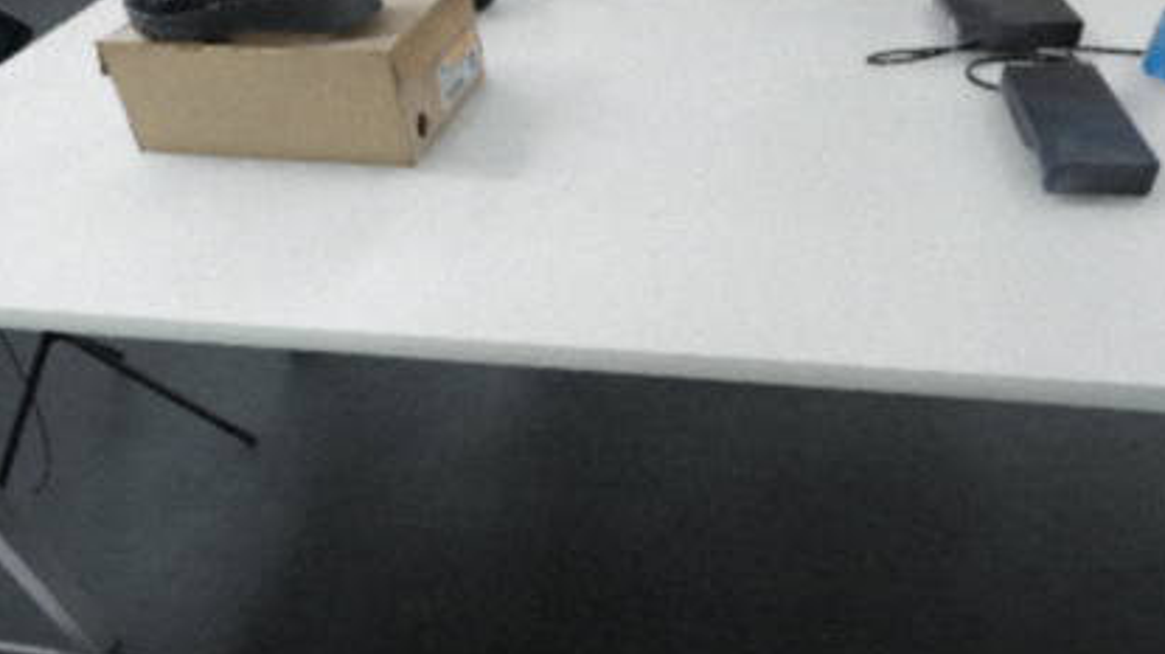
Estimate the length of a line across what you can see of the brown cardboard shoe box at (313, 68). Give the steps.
True size ≈ 38.5 cm
Edge pixels: (101, 68), (484, 68)
Size in the image = 484 - 101 = 383 px
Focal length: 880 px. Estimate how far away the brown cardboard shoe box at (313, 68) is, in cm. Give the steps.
Distance = focal length × true size / size in the image = 880 × 38.5 / 383 = 88.5 cm
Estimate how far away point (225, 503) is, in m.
1.519
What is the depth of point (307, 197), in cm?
85.4
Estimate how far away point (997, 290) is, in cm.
67.6
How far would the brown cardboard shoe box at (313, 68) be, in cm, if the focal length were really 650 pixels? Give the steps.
Distance = focal length × true size / size in the image = 650 × 38.5 / 383 = 65.3 cm
